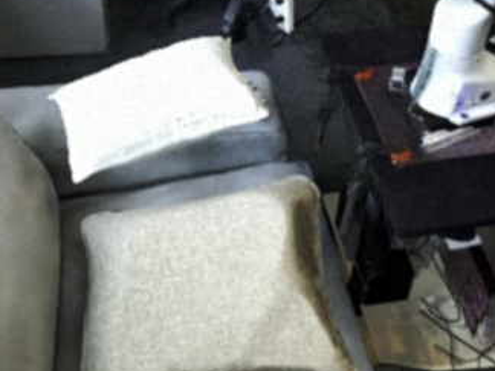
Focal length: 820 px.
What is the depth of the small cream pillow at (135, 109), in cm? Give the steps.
True span ≈ 37.4 cm
Edges: (67, 134), (239, 73)
Apparent span = √((239 − 67)² + (134 − 73)²) = 182 px
Distance = focal length × true span ÷ apparent span = 820 × 37.4 ÷ 182 = 168.5 cm
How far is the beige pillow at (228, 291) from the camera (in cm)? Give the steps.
True span ≈ 46.6 cm
Edges: (85, 304), (322, 283)
Apparent span = √((322 − 85)² + (304 − 283)²) = 238 px
Distance = focal length × true span ÷ apparent span = 820 × 46.6 ÷ 238 = 160.6 cm
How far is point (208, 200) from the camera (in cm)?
170.9
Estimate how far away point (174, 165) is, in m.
2.019
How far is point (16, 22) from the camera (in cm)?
274.8
